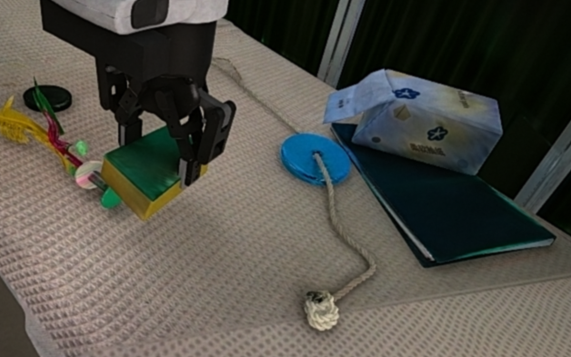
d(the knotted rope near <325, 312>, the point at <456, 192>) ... 32cm
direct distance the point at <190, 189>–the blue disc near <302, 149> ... 18cm
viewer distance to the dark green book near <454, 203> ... 63cm
